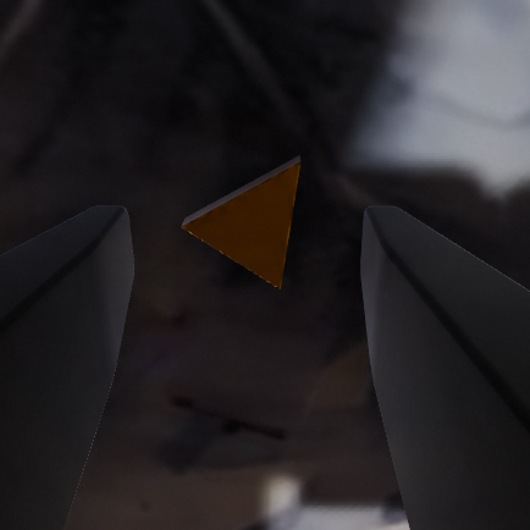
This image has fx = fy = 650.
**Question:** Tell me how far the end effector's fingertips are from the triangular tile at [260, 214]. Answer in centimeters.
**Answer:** 0.8 cm from the fingertips.

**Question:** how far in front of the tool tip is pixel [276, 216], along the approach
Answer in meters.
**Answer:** 0.008 m in the pointing direction.

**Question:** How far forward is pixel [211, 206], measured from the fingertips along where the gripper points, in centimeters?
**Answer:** It's 1.0 cm.

